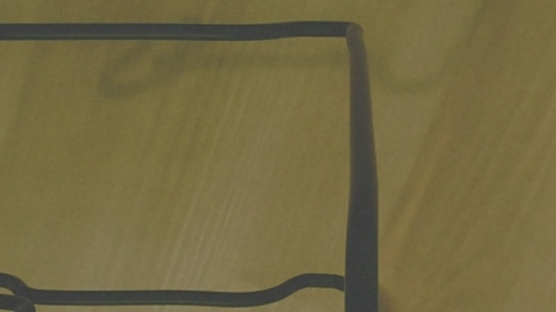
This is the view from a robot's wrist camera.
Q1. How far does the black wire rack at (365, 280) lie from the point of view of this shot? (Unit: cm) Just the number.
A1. 9.6

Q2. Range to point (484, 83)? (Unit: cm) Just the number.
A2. 28.0

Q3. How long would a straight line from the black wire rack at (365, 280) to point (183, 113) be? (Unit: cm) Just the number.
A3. 20.2

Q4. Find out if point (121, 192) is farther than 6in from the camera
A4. yes

